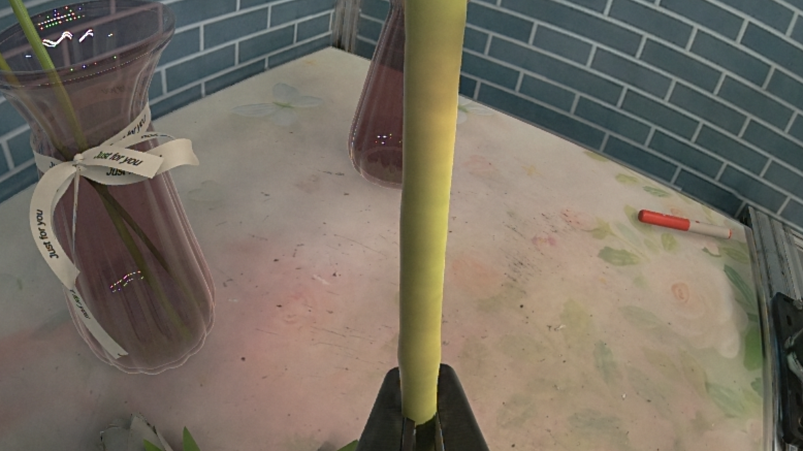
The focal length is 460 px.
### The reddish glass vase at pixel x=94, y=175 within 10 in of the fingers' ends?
Yep.

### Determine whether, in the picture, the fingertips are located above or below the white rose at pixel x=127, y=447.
Above.

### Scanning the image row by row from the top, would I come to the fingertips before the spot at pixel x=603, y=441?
Yep.

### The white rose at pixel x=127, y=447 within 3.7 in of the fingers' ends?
Nope.

